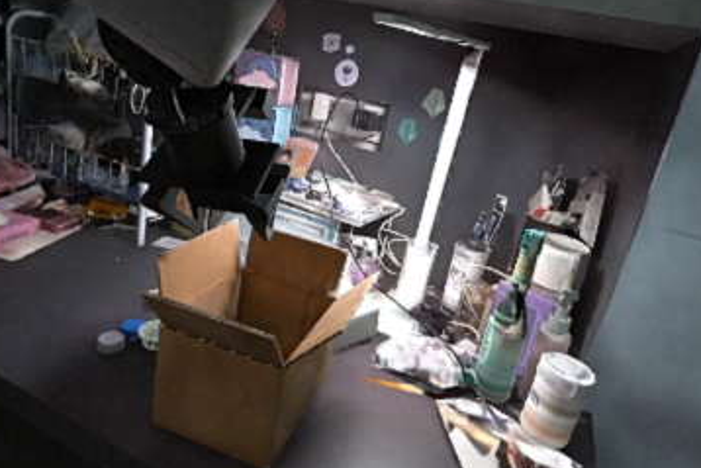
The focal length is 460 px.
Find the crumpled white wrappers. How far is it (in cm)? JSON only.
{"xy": [421, 355], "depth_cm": 65.0}
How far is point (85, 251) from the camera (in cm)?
78.9
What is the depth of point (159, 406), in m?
0.472
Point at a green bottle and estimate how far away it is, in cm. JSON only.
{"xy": [496, 357], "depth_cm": 60.1}
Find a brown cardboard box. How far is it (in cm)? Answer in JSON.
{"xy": [247, 318], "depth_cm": 60.9}
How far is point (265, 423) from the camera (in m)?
0.440
